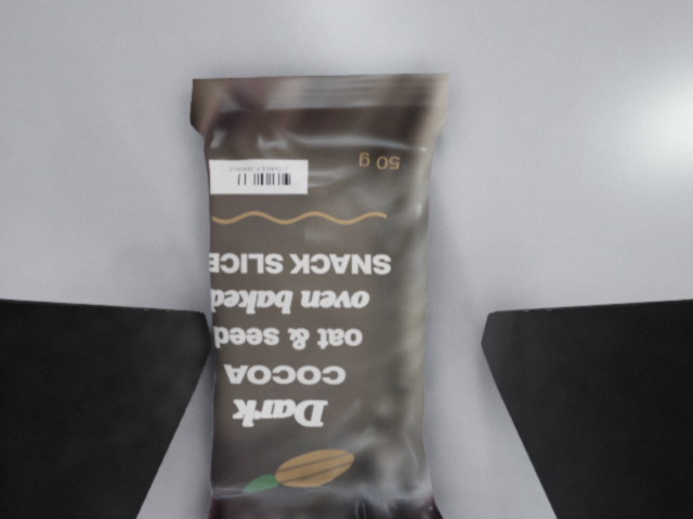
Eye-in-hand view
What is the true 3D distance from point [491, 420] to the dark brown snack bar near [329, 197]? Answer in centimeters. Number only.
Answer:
7.9
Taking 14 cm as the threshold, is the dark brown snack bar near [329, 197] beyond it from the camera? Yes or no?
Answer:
No
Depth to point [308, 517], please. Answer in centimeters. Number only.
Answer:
11.1
